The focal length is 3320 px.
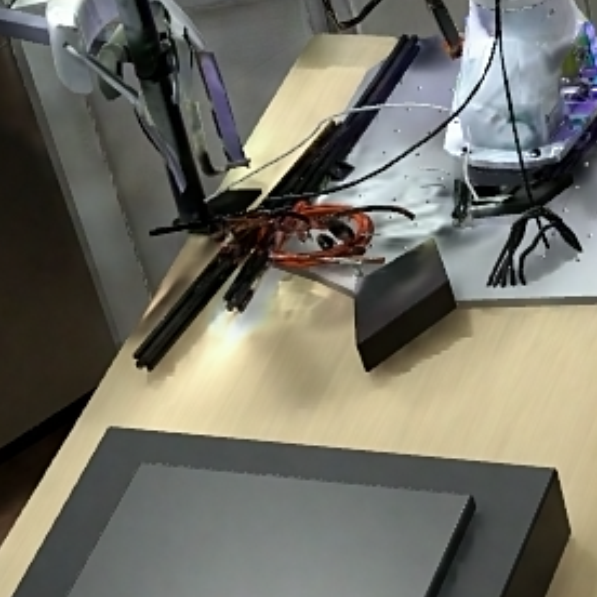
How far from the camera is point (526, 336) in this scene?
11.399 ft

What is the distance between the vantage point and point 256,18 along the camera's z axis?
13.920 ft

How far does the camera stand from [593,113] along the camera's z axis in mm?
3659

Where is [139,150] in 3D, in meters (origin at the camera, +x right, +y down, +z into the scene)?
(-0.209, -0.195, 4.368)

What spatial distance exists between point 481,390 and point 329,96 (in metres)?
0.585

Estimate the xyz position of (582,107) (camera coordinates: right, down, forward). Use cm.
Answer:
(31.4, -21.2, 366.5)

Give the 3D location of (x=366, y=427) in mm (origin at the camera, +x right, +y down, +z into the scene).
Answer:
(70, 132, 3419)

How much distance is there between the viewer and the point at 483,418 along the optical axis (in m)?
3.390

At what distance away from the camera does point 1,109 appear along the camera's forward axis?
4266 mm

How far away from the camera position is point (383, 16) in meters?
4.576

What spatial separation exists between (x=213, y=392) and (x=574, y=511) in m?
0.457

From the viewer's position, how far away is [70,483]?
3.453 meters

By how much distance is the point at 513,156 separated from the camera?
3.623 metres

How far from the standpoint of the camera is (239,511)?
319.9 cm
